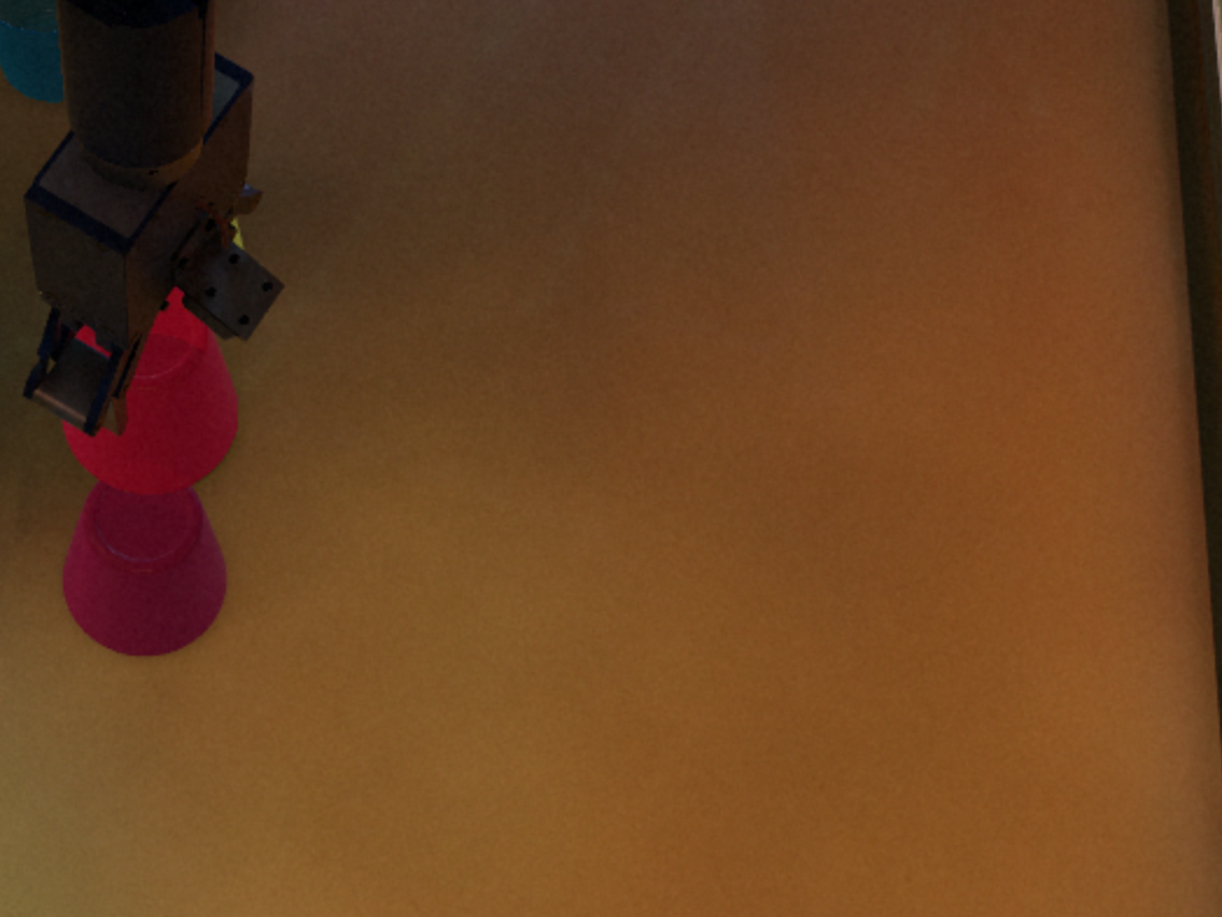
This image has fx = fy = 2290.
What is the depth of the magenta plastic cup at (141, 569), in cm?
104.7
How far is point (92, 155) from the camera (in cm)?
75.1
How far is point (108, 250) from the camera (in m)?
0.757
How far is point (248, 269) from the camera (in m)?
0.838
